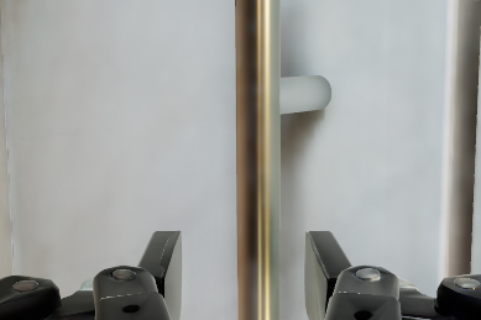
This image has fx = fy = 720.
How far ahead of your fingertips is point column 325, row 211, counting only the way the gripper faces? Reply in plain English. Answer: The forward distance from the fingertips along the tool axis to point column 325, row 211 is 3 cm.
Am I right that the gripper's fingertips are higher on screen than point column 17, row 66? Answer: No.
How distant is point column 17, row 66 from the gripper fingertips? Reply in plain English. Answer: Distance from the claw tips to point column 17, row 66 is estimated at 19 cm.
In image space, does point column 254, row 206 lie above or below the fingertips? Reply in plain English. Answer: Point column 254, row 206 appears above the fingertips in the 2D image.
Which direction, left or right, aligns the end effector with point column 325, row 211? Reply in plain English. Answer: With respect to the fingers, point column 325, row 211 is located on the right.
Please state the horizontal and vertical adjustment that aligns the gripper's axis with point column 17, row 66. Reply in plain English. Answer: To line the gripper up with point column 17, row 66 in its own frame, it should move 10 cm to the left and 5 cm up.
